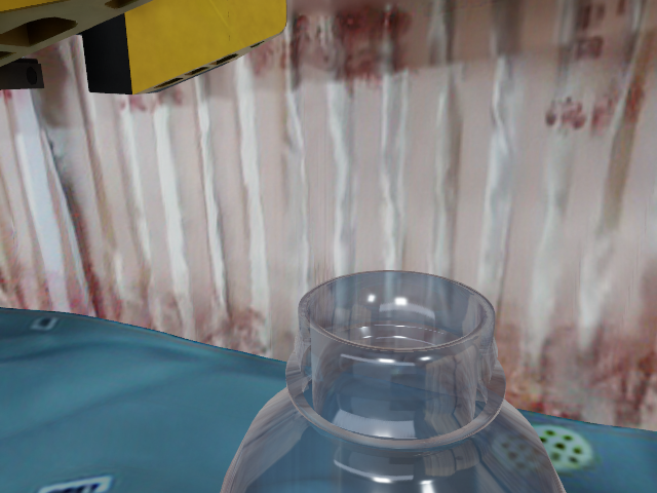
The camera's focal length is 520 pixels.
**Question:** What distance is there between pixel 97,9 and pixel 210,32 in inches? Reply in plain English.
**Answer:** Around 4.2 inches, point to point.

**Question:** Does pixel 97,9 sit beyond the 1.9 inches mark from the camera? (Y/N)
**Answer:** Y

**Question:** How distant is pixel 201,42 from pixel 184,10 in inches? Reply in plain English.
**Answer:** Around 0.5 inches.

